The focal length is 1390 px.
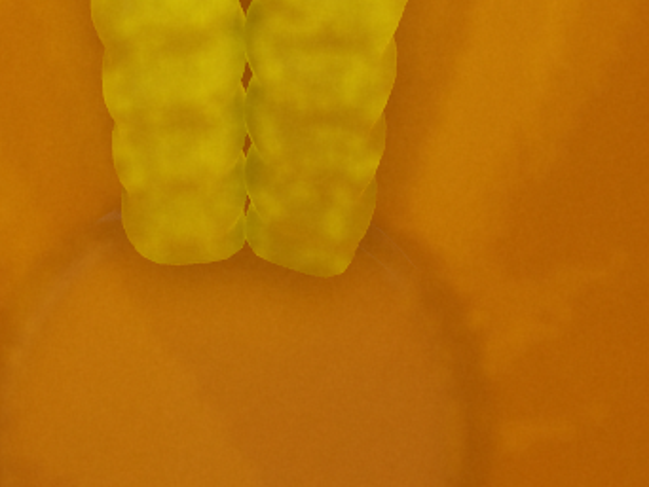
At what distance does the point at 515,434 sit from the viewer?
129 mm

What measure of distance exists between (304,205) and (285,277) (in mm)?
17

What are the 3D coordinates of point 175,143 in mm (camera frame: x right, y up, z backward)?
(-13, 9, -117)

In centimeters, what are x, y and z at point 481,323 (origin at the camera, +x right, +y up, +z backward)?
(1.5, -0.8, -13.5)

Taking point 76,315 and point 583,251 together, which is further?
point 76,315

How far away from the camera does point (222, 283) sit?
14.0cm

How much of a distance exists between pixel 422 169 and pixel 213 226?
0.066 feet

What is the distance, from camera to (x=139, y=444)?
134 millimetres

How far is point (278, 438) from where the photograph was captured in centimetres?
13.6

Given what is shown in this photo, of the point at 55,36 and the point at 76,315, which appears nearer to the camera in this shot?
the point at 55,36

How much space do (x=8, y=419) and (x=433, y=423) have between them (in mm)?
41

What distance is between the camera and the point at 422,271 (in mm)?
140

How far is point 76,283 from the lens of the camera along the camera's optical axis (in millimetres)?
139

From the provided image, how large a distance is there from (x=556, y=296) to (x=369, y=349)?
0.02 m

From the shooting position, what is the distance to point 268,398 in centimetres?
13.7

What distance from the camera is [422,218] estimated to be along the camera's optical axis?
0.446ft

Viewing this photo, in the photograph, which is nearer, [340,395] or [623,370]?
[623,370]

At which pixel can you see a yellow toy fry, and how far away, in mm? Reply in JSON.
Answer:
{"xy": [327, 35], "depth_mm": 103}
